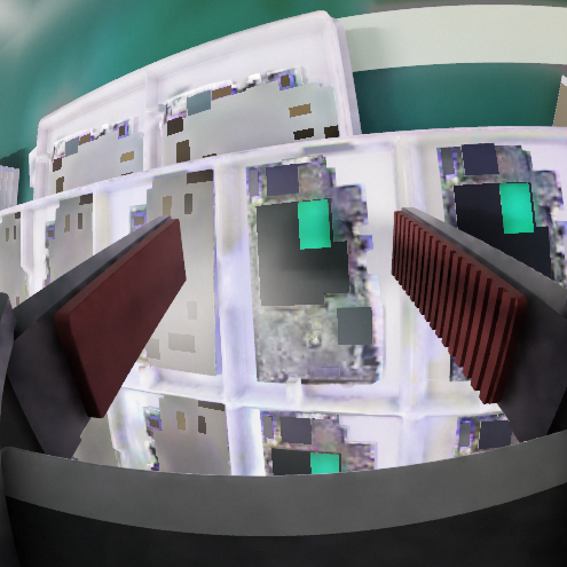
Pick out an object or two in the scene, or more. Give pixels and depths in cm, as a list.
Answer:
- circuit board [320, 317]: 15.1 cm
- white tray [400, 423]: 14.3 cm

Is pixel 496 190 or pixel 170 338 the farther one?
pixel 170 338

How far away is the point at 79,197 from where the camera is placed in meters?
0.193

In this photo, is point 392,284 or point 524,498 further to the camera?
point 392,284

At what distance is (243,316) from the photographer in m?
0.165

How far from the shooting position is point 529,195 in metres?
0.120

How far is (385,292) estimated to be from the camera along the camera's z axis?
5.67 inches

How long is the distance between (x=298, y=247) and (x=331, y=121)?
0.198 ft

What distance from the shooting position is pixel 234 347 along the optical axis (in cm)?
16.3

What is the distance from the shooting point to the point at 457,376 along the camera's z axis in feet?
0.441

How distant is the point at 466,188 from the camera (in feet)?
0.422

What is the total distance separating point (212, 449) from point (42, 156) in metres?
0.224

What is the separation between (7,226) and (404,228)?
0.875 feet

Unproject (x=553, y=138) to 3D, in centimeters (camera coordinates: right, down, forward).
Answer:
(10.6, -5.6, 11.3)

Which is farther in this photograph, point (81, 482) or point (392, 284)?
point (392, 284)

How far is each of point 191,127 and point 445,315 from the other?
15.9 cm

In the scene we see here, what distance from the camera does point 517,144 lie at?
0.398 feet

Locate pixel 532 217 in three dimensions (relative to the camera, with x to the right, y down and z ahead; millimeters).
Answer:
(95, -24, 120)
